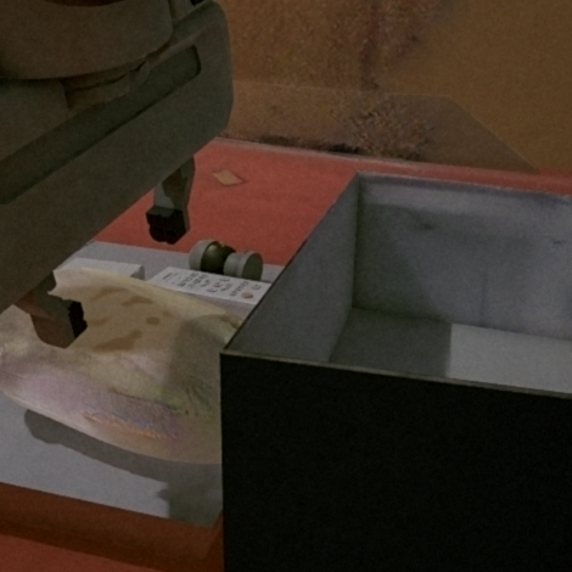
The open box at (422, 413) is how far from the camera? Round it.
Around 0.28 m.

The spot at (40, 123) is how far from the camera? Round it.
Around 0.28 m.

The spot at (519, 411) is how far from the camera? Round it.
Around 0.27 m.

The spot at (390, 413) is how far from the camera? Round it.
Around 0.29 m.

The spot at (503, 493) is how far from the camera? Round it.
Around 0.29 m.

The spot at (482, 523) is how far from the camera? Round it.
Around 0.30 m.

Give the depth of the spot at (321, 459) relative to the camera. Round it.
The depth is 0.30 m.

